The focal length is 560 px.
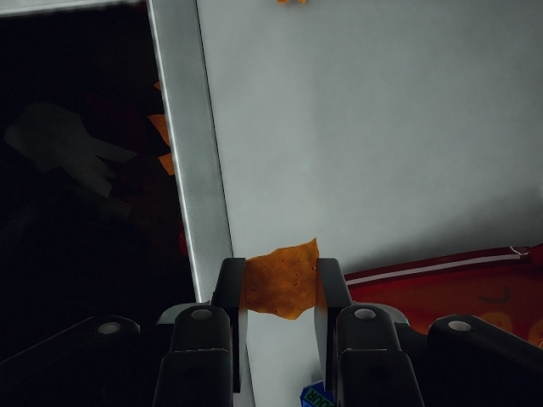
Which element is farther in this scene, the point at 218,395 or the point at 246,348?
the point at 246,348

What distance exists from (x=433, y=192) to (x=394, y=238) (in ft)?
0.082

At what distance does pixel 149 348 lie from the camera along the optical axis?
115 millimetres

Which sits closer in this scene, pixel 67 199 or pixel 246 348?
pixel 246 348

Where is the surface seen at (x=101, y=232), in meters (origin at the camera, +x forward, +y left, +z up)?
(0.610, 0.186, -0.032)

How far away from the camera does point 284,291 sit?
0.163m

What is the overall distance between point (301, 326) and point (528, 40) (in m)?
0.147

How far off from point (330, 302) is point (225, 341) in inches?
1.28

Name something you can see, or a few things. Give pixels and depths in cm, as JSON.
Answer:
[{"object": "corn chip", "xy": [293, 272], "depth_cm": 16.1}]

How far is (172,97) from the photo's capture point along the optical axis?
0.215 meters

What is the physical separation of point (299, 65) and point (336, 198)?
0.055m

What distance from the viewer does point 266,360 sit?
9.70 inches

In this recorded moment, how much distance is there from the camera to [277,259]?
16.0 cm

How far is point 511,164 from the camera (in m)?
0.227

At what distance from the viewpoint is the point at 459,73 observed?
0.712 feet

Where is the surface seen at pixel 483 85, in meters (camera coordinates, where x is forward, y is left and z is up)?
(0.218, -0.083, 0.046)

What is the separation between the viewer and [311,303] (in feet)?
0.537

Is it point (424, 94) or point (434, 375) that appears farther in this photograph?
point (424, 94)
